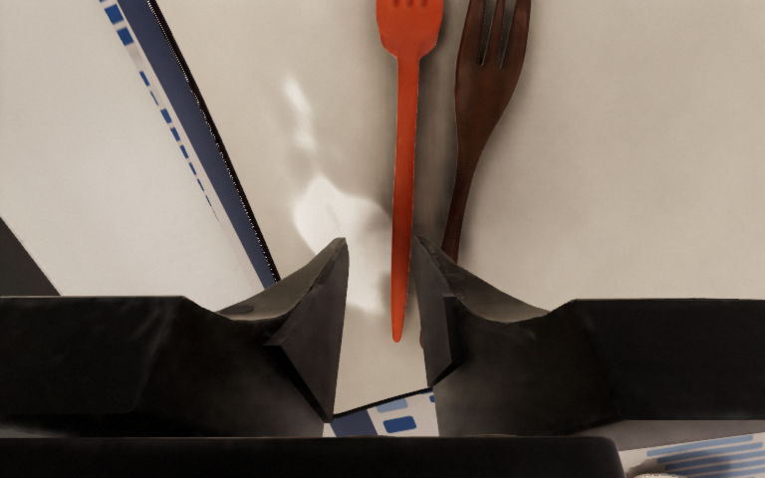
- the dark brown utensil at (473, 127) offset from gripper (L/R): right: 3.5 cm
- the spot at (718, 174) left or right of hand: right
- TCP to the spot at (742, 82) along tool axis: 4.0 cm
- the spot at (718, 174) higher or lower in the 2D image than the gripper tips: higher
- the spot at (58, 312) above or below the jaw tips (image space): below
